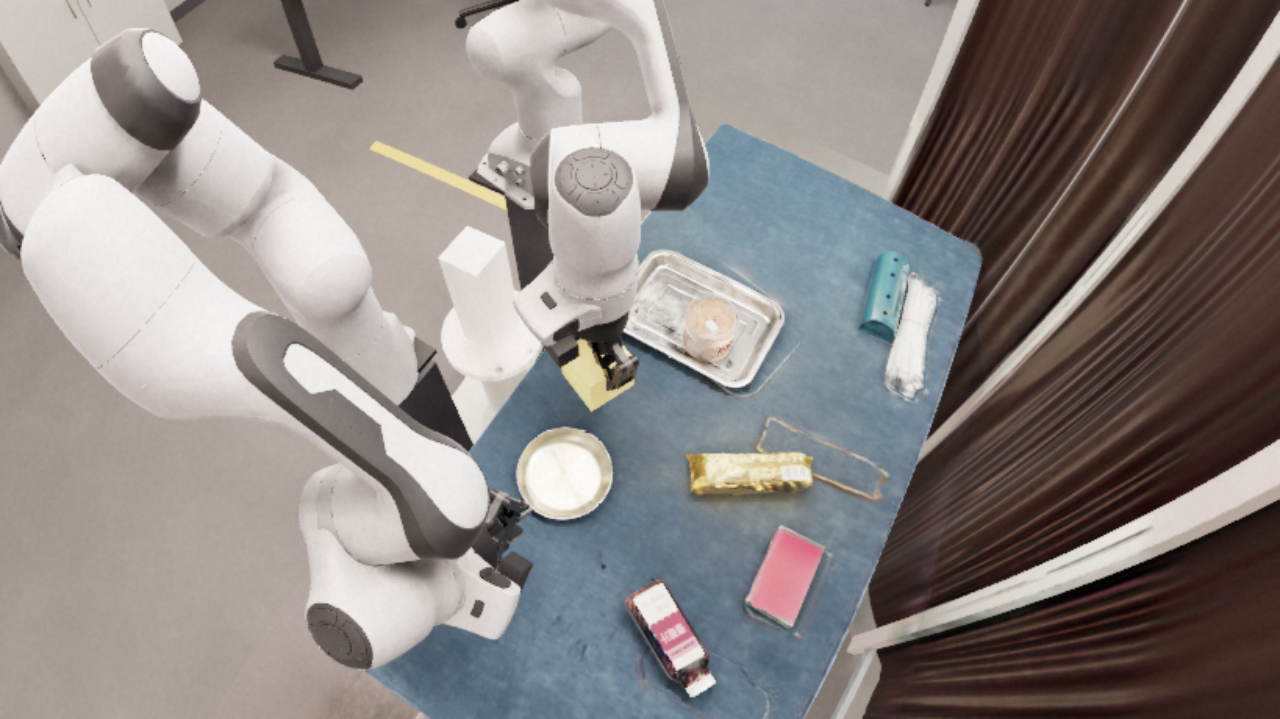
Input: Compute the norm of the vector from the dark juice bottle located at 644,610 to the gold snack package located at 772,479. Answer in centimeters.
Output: They're about 25.0cm apart.
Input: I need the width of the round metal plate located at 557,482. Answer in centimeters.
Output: Roughly 13.5cm.
